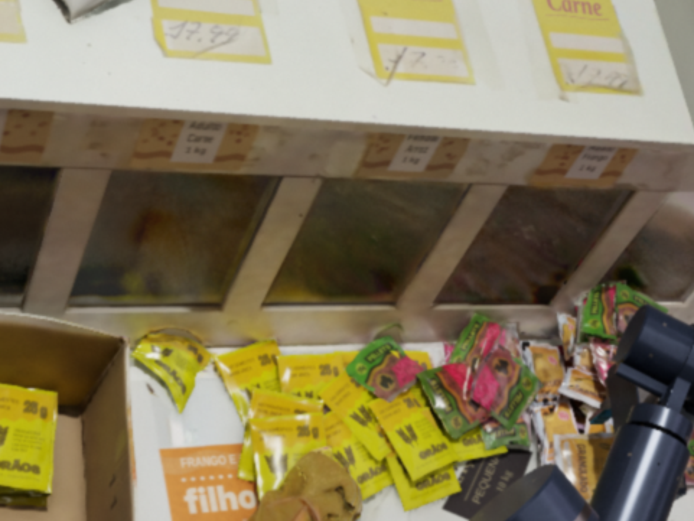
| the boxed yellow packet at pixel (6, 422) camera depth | 1.4 metres |
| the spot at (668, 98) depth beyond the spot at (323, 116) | 0.2 metres |
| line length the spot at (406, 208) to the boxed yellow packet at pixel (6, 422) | 0.5 metres |
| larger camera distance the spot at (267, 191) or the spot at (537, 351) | The spot at (537, 351) |
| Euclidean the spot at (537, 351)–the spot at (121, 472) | 0.6 metres |
